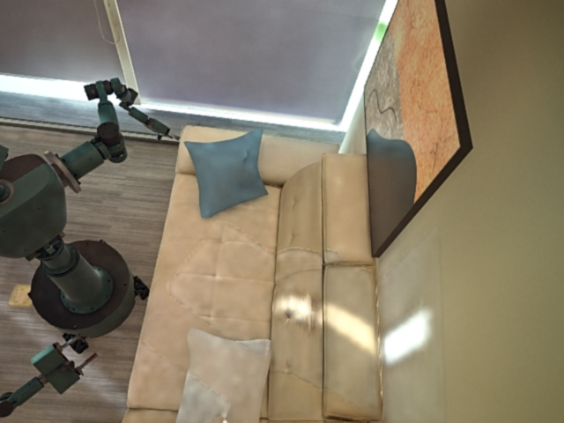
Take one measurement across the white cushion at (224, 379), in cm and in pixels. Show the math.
Real span ≈ 34.9 cm
Edge pixels: (186, 375), (265, 385)
Apparent span = √((265 - 186)² + (385 - 375)²) = 80 px
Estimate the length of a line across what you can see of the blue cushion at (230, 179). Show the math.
Real span ≈ 35.3 cm
Edge pixels: (223, 140), (235, 205)
Apparent span = √((235 - 223)² + (205 - 140)²) = 66 px
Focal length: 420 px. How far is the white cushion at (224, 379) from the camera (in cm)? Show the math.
Depth = focal length · real span / apparent span = 420 · 34.9 / 80 = 183.2 cm
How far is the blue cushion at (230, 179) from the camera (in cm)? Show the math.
Depth = focal length · real span / apparent span = 420 · 35.3 / 66 = 224.6 cm
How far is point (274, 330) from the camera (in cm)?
198.6
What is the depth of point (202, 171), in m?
2.214
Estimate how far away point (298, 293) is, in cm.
189.8
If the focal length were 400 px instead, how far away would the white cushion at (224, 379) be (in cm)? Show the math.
Depth = focal length · real span / apparent span = 400 · 34.9 / 80 = 174.5 cm
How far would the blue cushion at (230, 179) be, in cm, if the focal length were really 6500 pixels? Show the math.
Depth = focal length · real span / apparent span = 6500 · 35.3 / 66 = 3476.5 cm
